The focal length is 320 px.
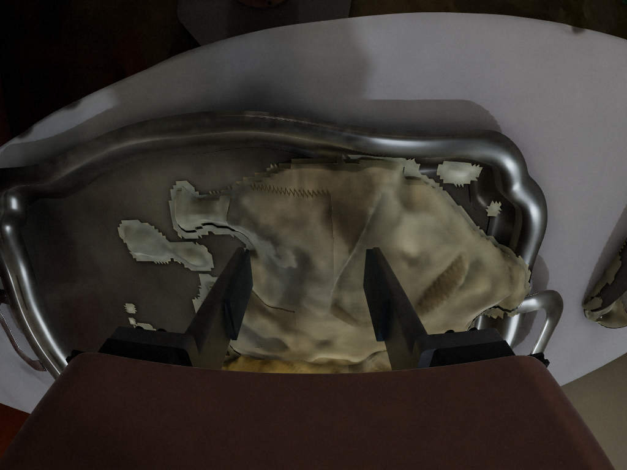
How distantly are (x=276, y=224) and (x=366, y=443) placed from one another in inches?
5.05

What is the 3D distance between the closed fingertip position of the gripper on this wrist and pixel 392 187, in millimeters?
64

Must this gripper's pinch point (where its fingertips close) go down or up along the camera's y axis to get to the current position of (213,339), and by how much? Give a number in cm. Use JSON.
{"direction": "down", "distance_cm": 1.9}

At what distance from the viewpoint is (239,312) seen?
0.417ft

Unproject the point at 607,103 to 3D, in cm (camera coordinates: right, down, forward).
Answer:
(23.6, -10.6, 16.0)

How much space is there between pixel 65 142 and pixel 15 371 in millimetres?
401

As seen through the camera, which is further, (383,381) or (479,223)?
(479,223)

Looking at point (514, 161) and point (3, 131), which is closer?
point (514, 161)

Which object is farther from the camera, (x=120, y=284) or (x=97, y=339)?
(x=97, y=339)

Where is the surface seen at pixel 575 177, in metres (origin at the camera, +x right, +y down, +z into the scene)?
(0.206, -0.045, 0.186)

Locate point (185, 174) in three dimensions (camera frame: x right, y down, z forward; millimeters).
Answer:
(-81, -38, 186)

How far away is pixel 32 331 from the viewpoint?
22.6cm

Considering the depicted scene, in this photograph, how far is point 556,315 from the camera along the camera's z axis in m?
0.202

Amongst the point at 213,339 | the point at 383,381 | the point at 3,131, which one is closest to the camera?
the point at 383,381

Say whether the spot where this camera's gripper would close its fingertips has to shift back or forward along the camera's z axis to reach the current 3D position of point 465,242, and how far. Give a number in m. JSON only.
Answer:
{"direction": "forward", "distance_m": 0.027}

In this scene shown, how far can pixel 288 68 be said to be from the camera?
6.49 inches

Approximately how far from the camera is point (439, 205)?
18.0cm

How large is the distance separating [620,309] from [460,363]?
1.101 ft

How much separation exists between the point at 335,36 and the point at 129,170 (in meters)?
0.156

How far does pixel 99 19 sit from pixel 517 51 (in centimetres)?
112.0

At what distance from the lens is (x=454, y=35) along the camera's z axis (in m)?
0.153

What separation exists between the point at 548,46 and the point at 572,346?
310 millimetres

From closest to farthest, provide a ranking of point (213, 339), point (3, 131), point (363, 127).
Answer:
point (213, 339)
point (363, 127)
point (3, 131)

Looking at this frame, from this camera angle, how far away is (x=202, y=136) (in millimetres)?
171

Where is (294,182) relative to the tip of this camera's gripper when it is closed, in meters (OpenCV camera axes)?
(-0.008, -0.046, 0.019)

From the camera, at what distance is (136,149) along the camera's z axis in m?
0.175

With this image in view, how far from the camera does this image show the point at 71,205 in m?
0.193
